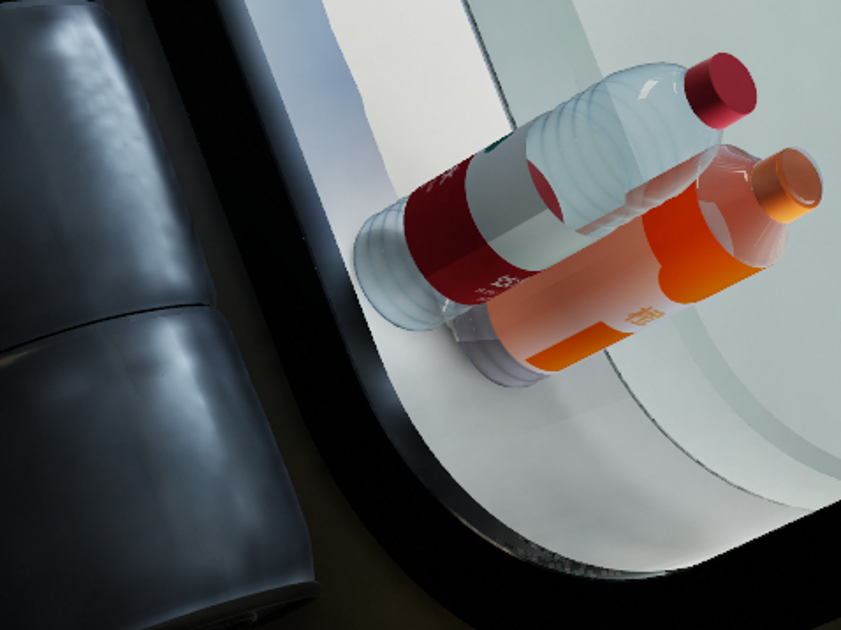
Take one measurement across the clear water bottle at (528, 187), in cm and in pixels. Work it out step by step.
Actual size ≈ 6.2 cm
Edge pixels: (501, 139), (568, 256)
Apparent size = √((568 − 501)² + (256 − 139)²) = 135 px
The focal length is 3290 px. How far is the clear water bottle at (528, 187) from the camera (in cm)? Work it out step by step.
Distance = focal length × actual size ÷ apparent size = 3290 × 6.2 ÷ 135 = 151.1 cm
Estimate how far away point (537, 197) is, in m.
1.476
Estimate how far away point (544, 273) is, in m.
1.542
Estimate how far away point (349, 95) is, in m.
1.605
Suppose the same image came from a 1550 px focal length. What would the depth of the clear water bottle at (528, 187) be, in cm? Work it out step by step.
Distance = focal length × actual size ÷ apparent size = 1550 × 6.2 ÷ 135 = 71.2 cm
